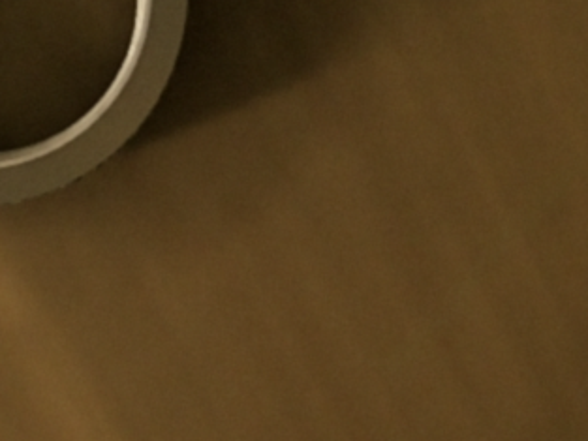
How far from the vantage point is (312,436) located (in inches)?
13.68

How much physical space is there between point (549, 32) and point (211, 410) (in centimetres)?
12.8

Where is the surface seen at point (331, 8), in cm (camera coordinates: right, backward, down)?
(0.9, -33.7, -5.3)

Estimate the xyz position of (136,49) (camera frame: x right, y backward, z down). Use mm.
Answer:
(-34, -292, -37)

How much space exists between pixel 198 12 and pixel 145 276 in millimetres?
67

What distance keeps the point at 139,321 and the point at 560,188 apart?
112 millimetres

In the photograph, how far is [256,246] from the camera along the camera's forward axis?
0.340 metres

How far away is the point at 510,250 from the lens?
0.350m

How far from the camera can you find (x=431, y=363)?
350 millimetres

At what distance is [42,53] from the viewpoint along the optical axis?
327mm

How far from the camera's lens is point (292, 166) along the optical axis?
33.9cm

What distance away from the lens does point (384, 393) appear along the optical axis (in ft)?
1.146

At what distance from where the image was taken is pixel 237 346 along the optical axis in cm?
34.2

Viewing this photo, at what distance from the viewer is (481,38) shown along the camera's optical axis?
0.344 m

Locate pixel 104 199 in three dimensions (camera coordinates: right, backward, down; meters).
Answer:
(-0.047, -0.333, -0.005)
